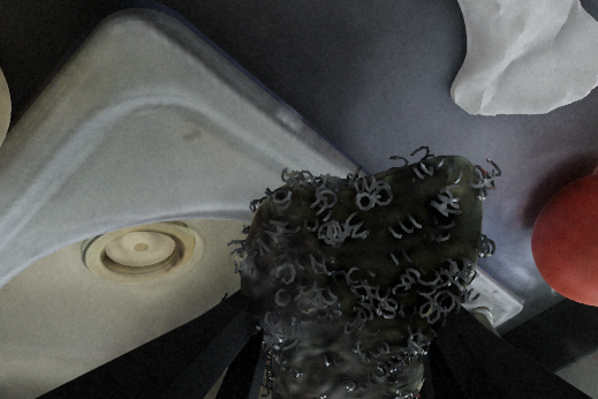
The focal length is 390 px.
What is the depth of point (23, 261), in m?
0.138
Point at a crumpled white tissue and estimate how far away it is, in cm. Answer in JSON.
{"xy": [531, 39], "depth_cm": 12.7}
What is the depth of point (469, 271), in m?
0.084
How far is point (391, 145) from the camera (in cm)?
16.1
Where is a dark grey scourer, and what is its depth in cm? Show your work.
Location: (378, 245)
Edge pixels: (252, 308), (476, 274)
Size in pixels = √((476 - 252)² + (308 - 274)²) = 227 px
Physical size ≈ 5.2 cm
Depth = focal length · physical size / size in pixels = 390 · 5.2 / 227 = 8.9 cm
